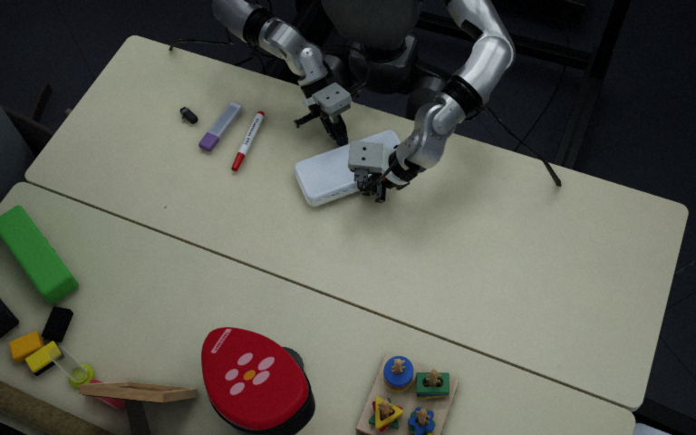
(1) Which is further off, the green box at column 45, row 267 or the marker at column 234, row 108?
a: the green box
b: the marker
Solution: b
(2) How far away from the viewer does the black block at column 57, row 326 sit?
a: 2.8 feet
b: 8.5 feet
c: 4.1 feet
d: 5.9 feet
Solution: c
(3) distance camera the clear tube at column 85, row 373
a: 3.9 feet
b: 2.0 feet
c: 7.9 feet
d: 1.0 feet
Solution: a
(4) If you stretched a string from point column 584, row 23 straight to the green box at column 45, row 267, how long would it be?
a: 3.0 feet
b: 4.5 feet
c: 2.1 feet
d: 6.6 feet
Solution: d
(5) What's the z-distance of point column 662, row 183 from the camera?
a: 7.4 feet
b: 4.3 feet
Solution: a
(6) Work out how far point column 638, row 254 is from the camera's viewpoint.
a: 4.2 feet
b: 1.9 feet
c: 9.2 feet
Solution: a
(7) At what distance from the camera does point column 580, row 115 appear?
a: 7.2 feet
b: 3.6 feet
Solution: a
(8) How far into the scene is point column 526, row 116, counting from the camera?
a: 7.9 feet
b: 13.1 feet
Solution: a
